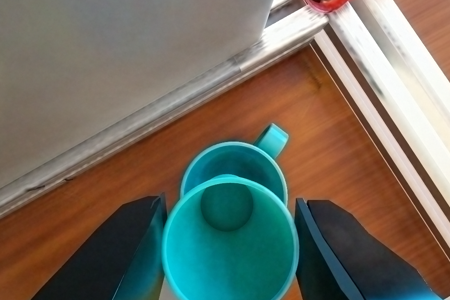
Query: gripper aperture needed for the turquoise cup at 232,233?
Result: 0.042 m
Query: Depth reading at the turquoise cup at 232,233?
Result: 0.116 m
